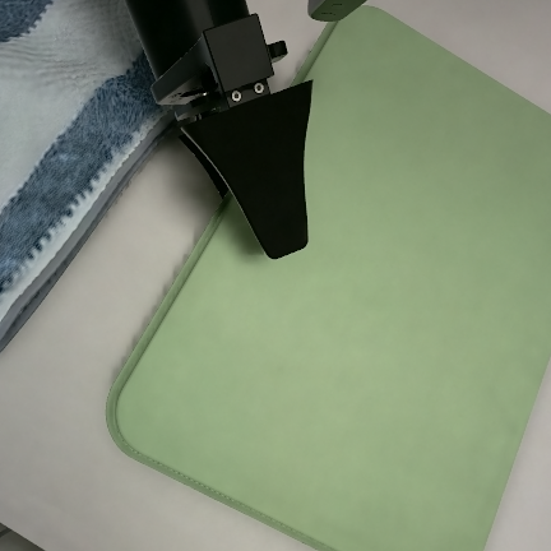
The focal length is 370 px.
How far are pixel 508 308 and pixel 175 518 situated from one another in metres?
0.273

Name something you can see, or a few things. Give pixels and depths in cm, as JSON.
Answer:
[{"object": "green tray", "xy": [231, 394], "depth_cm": 22.1}]

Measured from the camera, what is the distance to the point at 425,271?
0.845 ft

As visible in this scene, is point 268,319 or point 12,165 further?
point 12,165

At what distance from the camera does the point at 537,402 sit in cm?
26.9

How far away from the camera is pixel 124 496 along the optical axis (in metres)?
0.242

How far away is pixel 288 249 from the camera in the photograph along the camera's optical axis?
0.186 metres

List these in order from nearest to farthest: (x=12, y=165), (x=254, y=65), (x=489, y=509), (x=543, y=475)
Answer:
(x=254, y=65)
(x=489, y=509)
(x=543, y=475)
(x=12, y=165)

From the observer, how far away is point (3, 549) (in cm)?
23.2

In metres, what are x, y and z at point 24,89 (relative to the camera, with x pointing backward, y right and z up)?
(-0.292, -0.194, 0.143)

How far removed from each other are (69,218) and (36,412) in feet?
0.461

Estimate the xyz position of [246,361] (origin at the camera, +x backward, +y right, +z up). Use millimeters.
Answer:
(-227, -18, -54)

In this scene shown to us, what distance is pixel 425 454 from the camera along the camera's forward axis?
0.233m

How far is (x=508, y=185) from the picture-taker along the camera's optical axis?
28.1cm

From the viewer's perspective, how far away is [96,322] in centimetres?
27.1

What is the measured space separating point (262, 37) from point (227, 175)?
5.0cm

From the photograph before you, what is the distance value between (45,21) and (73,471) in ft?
1.157
